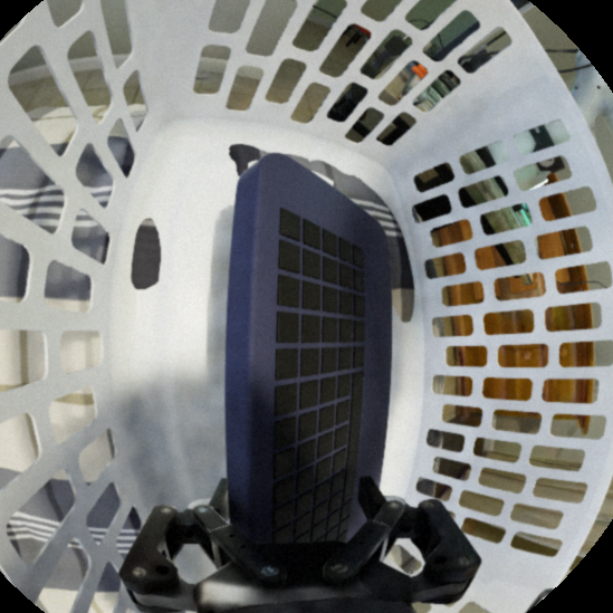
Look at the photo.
Is the point at (264, 424) or the white laundry basket at pixel (166, 375) the nearer one?
point at (264, 424)
Taking the point at (64, 473) as the reference, how far behind it is the point at (537, 308) in depth, in cm? Round it. Digits only.
6
The point at (383, 411) is further than the point at (346, 353) by how much, in cm? Round it. Digits only.
5
In this image, is the point at (325, 586) over 4 cm away from the camera? Return a boolean.
true
what is distance of the point at (322, 260) to the camera
Report lengths in cm. Round it. Digits only.
17
Find the distance between the white laundry basket at pixel (166, 375) and the point at (346, 353). Report lengths in cm. Round it. Digits only.
13
